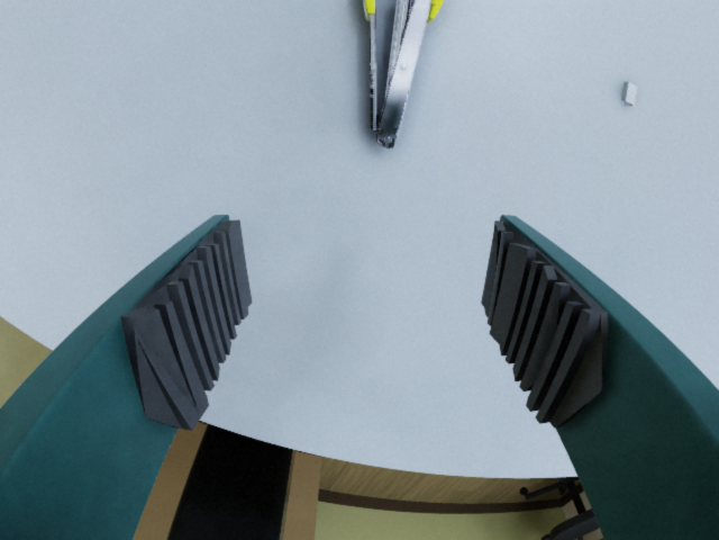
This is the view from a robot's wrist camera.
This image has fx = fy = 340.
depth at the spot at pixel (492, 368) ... 240 millimetres
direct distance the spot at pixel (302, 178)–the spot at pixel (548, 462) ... 412 millimetres
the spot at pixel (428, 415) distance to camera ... 264 millimetres
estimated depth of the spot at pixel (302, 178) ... 177 millimetres
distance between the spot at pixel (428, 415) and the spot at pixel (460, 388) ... 39 millimetres
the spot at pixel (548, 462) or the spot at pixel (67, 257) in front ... the spot at pixel (67, 257)
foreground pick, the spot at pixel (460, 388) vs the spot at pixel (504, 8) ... the spot at pixel (504, 8)
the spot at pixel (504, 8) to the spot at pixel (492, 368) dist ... 244 millimetres
